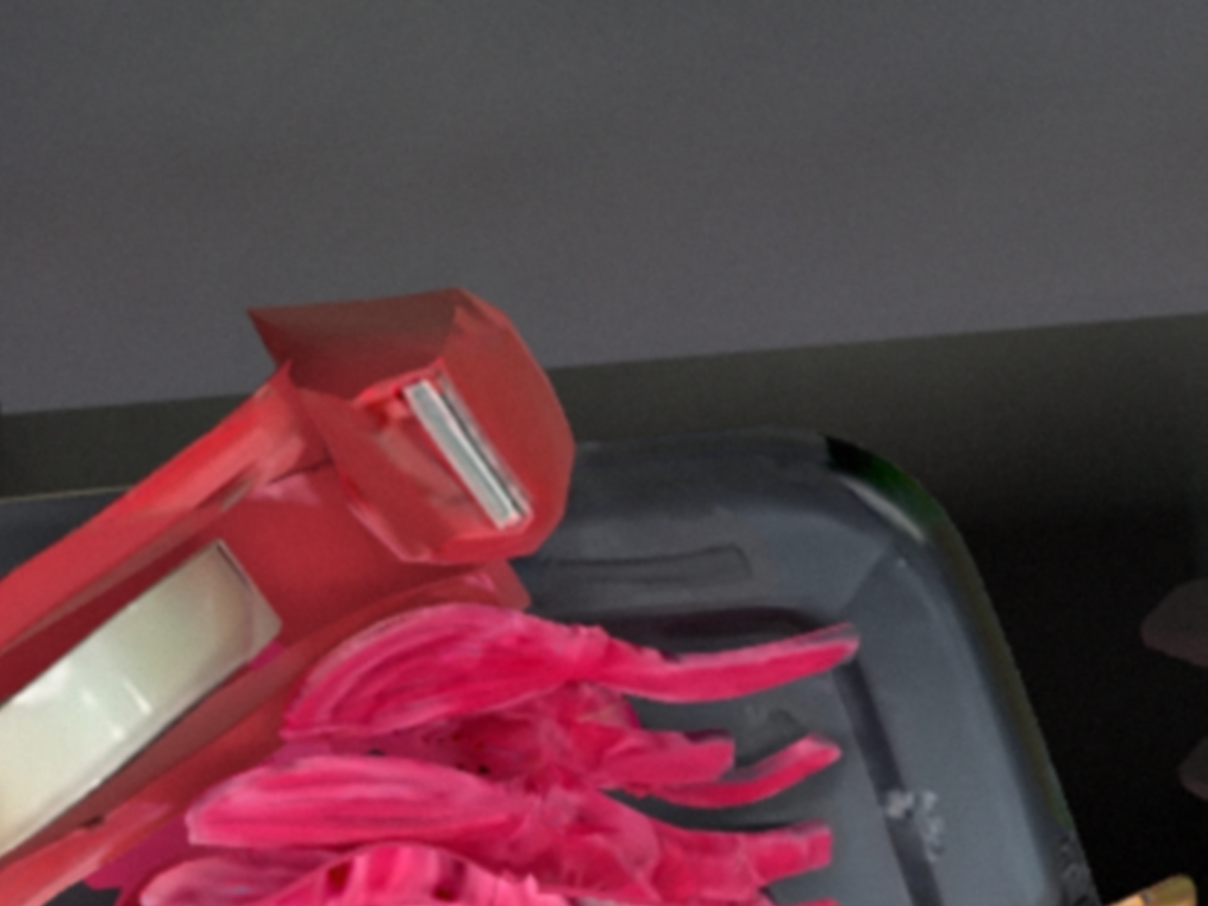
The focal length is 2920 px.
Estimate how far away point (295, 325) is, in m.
0.609
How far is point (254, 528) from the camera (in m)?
0.618
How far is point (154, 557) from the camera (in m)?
0.615
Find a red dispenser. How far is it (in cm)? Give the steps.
Pixel: (216, 625)
Edges: (27, 682), (102, 785)
Span in the image = √((102 − 27)² + (785 − 682)²) = 127 px
True span ≈ 2.4 cm
Distance from the camera = focal length × true span / span in the image = 2920 × 2.4 / 127 = 55.2 cm
